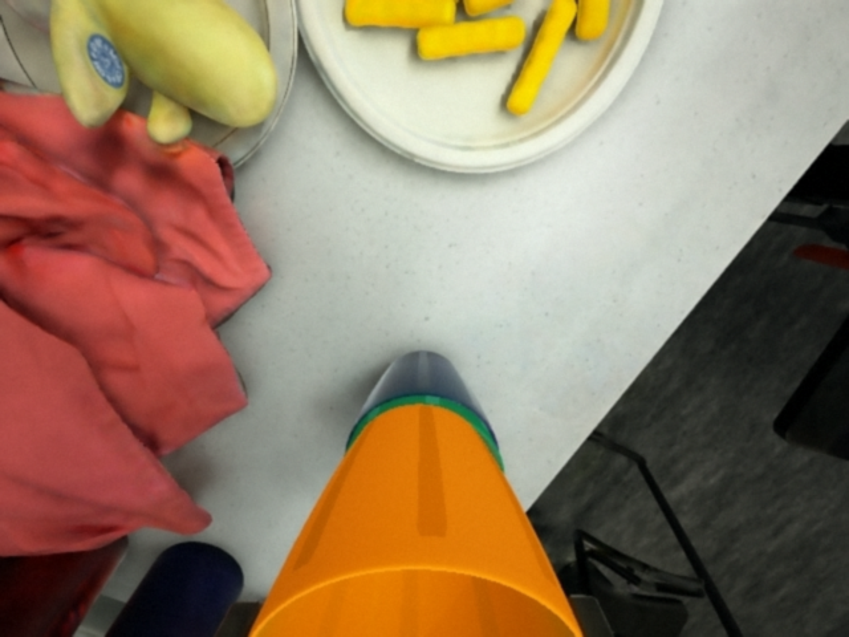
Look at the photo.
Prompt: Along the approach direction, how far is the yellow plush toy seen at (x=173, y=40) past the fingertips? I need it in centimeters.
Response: 8.2

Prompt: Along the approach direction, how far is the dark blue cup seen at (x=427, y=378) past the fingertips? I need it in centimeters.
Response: 11.2

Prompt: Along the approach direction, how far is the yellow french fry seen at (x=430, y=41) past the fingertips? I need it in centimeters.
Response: 12.7

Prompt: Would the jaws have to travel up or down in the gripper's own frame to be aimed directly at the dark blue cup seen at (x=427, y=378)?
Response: up

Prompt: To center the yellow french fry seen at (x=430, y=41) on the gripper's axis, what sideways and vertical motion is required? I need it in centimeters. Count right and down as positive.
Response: [0.5, -19.3]

